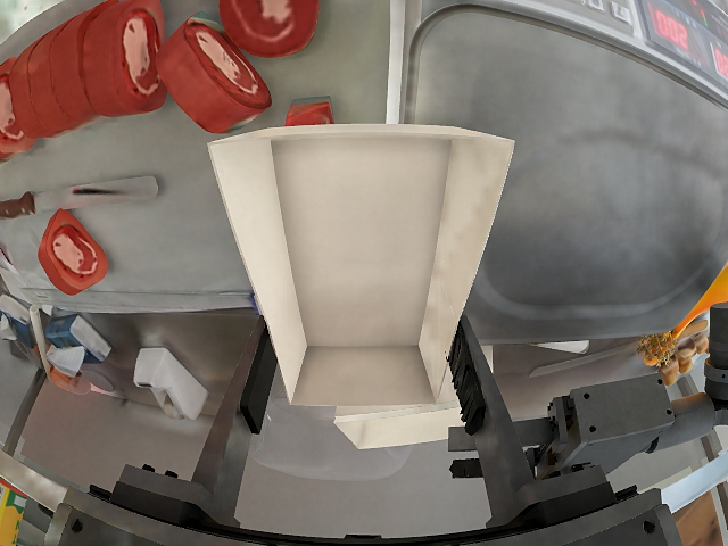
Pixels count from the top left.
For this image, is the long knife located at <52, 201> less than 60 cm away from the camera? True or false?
True
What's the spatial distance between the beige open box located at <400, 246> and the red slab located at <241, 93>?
13.5 cm
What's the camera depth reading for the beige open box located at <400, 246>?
14.6 cm
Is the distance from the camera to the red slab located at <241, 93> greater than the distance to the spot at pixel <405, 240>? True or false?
True
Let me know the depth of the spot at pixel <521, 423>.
22.1 cm
